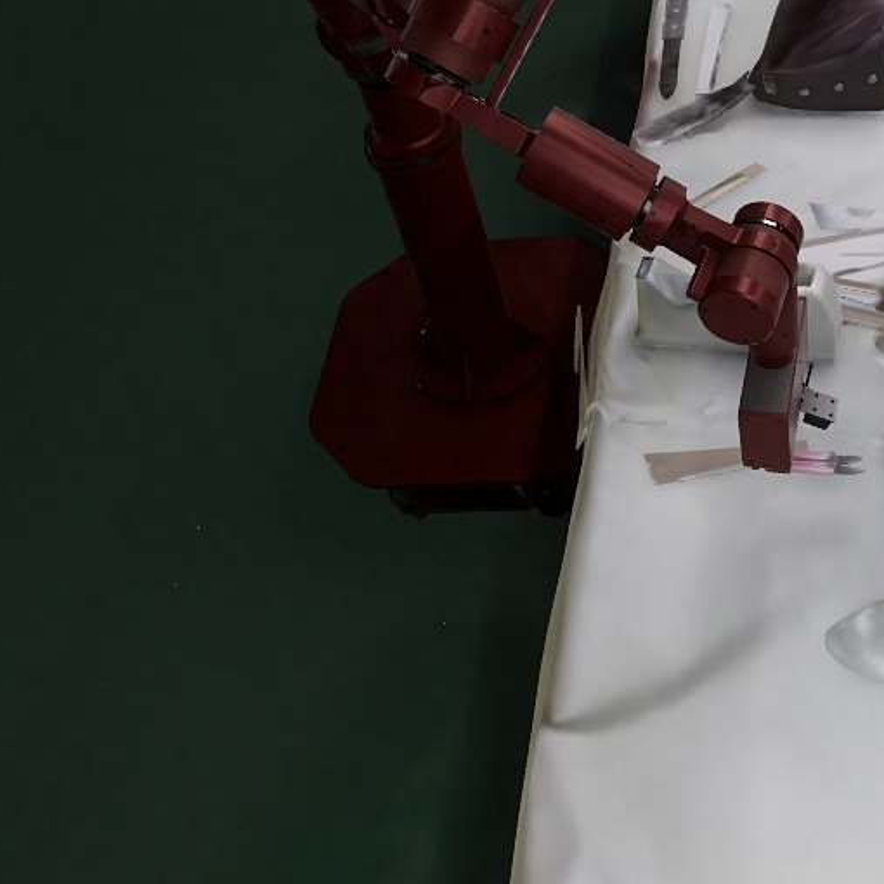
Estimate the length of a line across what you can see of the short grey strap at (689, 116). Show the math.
Real size ≈ 16.9 cm
Edges: (637, 143), (753, 85)
Apparent size = sqrt((753 - 637)^2 + (143 - 85)^2) = 130 px
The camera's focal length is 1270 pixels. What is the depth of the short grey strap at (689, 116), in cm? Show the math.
Depth = focal length * real size / apparent size = 1270 * 16.9 / 130 = 165.1 cm
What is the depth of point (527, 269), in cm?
232.8
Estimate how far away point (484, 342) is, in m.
2.103
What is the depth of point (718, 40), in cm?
180.4
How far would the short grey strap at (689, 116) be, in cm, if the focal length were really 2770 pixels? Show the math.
Depth = focal length * real size / apparent size = 2770 * 16.9 / 130 = 360.1 cm
